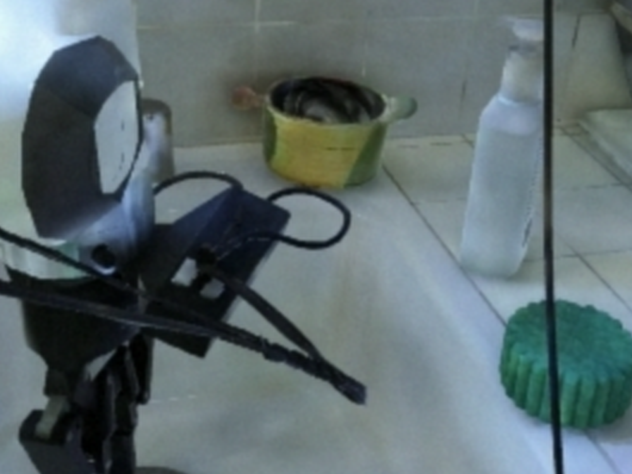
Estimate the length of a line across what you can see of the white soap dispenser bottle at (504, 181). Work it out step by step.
Actual span ≈ 14.2 cm
Edges: (491, 275), (517, 102)
Apparent span = sqrt((517 - 491)^2 + (275 - 102)^2) = 175 px
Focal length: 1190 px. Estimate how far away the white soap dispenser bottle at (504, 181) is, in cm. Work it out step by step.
Depth = focal length * actual span / apparent span = 1190 * 14.2 / 175 = 96.6 cm
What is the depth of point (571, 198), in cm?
109.0
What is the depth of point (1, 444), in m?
1.027
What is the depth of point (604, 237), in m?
1.032
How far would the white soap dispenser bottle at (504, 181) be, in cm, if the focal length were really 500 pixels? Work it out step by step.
Depth = focal length * actual span / apparent span = 500 * 14.2 / 175 = 40.6 cm
